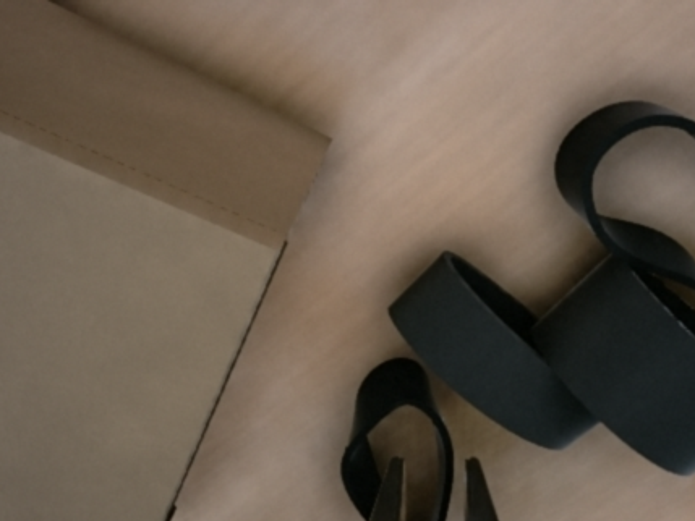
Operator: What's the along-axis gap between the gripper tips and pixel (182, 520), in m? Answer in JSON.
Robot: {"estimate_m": 0.011}
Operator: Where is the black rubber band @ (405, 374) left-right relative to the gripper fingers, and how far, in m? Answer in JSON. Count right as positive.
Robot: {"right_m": -0.006}
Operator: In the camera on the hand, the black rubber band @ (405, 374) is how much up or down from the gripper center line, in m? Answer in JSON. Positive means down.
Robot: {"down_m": -0.023}
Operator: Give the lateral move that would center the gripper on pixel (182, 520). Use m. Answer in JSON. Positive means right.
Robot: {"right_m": -0.064}
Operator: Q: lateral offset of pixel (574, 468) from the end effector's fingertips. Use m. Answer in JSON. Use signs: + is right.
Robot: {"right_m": 0.033}
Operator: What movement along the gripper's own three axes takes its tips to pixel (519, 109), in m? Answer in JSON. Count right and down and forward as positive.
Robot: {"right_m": 0.015, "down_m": -0.076, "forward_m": 0.012}
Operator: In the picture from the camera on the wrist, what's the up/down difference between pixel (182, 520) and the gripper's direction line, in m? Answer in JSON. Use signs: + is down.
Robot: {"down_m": 0.027}
